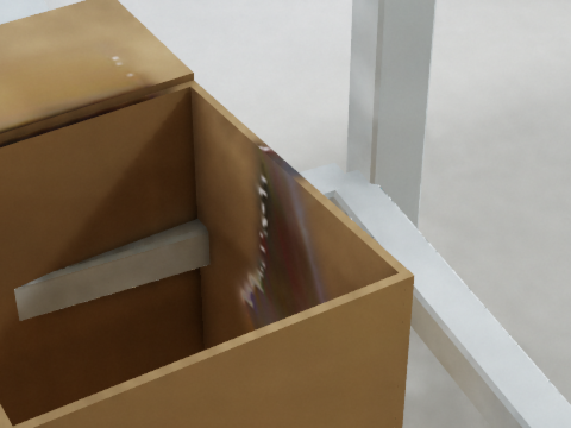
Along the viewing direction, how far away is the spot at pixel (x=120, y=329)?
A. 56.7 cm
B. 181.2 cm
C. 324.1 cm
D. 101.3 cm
D. 101.3 cm
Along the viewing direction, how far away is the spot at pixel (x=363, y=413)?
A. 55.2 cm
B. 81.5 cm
B. 81.5 cm
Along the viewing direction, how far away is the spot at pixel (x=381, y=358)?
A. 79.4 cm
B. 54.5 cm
A. 79.4 cm
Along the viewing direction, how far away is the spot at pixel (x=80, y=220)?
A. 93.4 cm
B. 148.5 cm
A. 93.4 cm
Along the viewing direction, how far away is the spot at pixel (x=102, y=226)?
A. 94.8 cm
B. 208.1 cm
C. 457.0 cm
A. 94.8 cm
